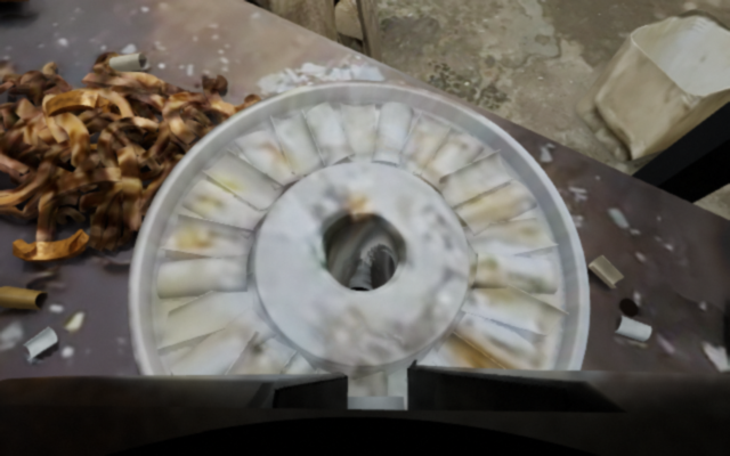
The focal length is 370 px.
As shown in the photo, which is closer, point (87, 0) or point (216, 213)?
point (216, 213)

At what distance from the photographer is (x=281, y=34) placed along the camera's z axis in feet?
0.863

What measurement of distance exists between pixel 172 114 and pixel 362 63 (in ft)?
0.413

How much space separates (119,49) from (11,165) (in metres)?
0.109

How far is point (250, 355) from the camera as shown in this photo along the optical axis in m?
0.101

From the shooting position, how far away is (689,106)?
2.842 feet

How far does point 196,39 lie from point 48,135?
11.7cm

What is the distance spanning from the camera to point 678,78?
42.58 inches

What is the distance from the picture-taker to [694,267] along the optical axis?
8.01 inches

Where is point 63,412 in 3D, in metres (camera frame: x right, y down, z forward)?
(-0.013, 0.008, 0.016)

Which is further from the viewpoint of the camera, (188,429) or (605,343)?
(605,343)

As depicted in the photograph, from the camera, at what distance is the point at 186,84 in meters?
0.242

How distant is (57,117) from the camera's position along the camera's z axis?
190 millimetres

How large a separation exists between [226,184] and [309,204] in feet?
0.097

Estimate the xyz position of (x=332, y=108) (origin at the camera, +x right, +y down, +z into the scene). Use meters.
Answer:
(-0.012, -0.044, 0.138)

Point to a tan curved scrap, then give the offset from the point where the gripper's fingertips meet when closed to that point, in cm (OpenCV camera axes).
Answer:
(18,294), offset (-16.8, -0.9, 8.8)

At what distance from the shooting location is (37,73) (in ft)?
0.714

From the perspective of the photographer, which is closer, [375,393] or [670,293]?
[375,393]
